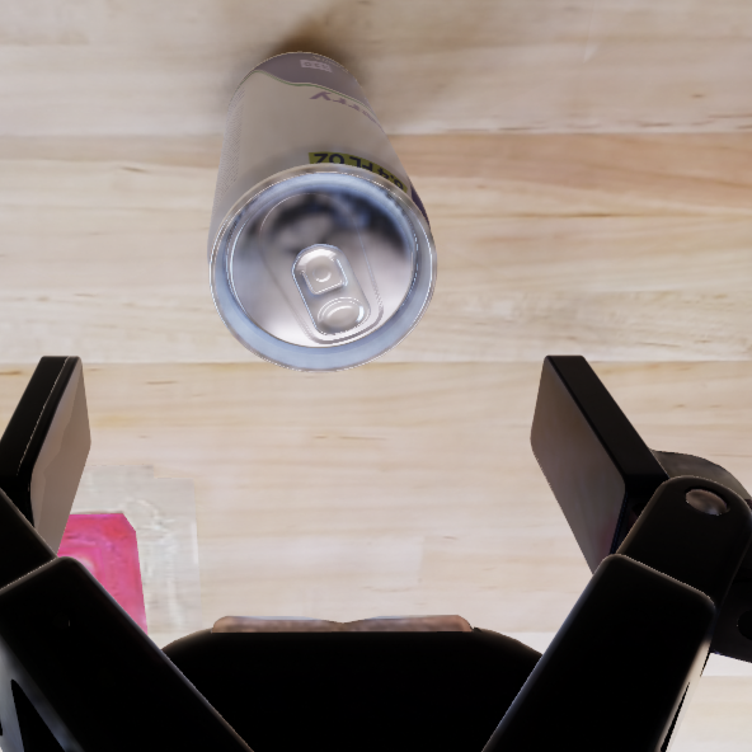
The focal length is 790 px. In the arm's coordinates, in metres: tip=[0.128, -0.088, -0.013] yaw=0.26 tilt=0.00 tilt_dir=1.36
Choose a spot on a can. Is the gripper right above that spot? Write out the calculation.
Can: at (347, 297)
Going straight down, the gripper lands at: (303, 311)
Error right in the picture ≈ 0.009 m
Error up in the picture ≈ 0.004 m
Picture right, in the arm's axes = (cos(yaw), sin(yaw)) = (cos(0.26), sin(0.26)) = (0.966, 0.257)
Picture up, in the arm's axes = (-sin(yaw), cos(yaw)) = (-0.257, 0.966)
Move = error right · picture right + error up · picture up = 0.009 · (0.966, 0.257) + 0.004 · (-0.257, 0.966) = (0.008, 0.006) m
Target = tip + move = (0.128, -0.088) + (0.008, 0.006) = (0.136, -0.082) m
Length of the move = √(0.008² + 0.006²) = 0.010 m
Lined up (within 0.02 m)? 0.010 < 0.02, so yes
